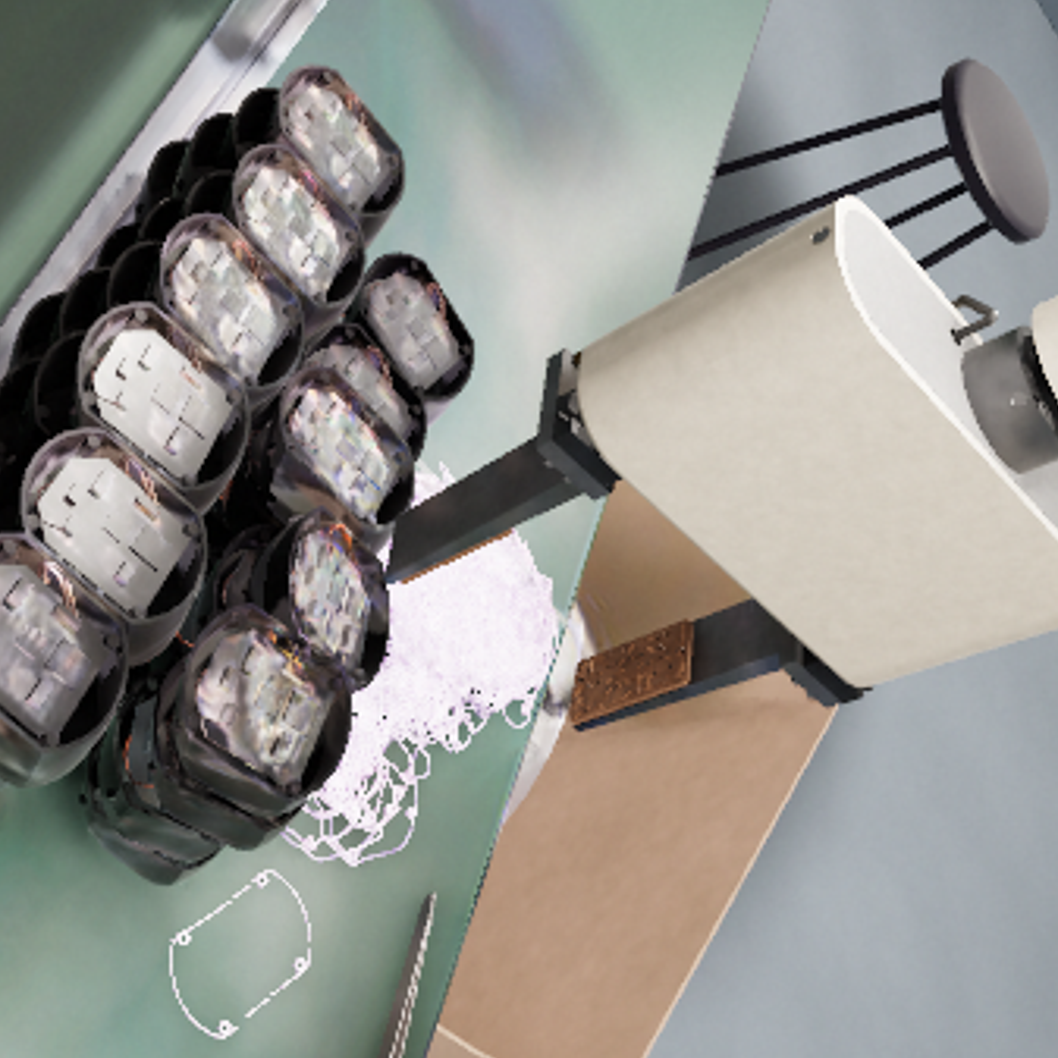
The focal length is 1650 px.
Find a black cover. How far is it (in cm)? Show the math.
Position in the image: (302, 714)
Edges: (185, 665), (338, 767)
Apparent span = √((338 - 185)² + (767 - 665)²) = 184 px
Real span ≈ 7.5 cm
Depth = focal length × real span / apparent span = 1650 × 7.5 / 184 = 67.3 cm
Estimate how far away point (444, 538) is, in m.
0.502
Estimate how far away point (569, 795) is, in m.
2.028
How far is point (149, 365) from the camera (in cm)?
66.6
